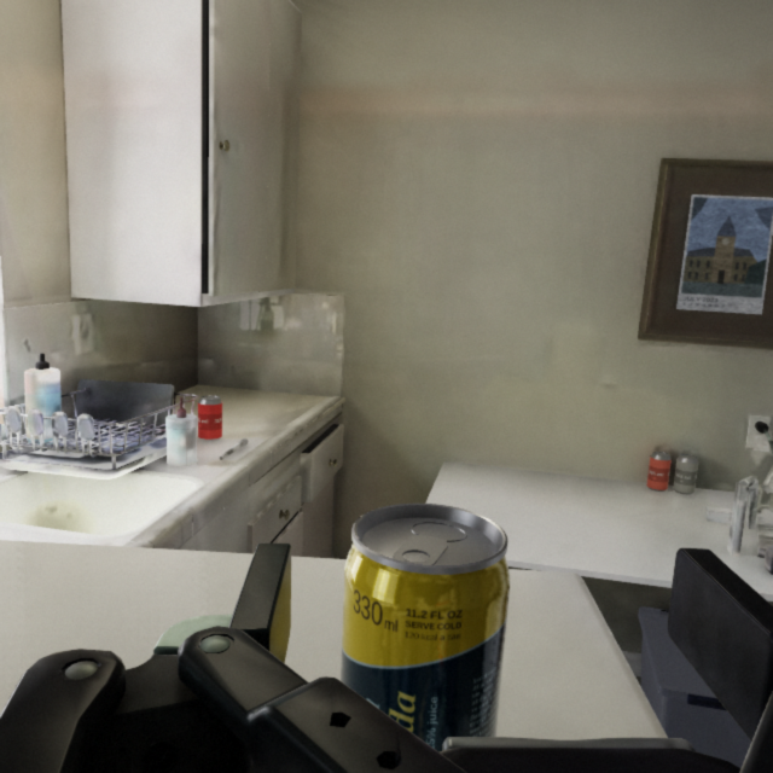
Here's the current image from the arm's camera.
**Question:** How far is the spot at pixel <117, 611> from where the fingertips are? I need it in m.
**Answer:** About 0.354 m from the spot at pixel <117, 611>.

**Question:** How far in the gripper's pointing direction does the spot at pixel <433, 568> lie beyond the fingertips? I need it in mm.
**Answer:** About 44 mm along the axis.

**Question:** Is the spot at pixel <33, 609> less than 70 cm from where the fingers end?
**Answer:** Yes.

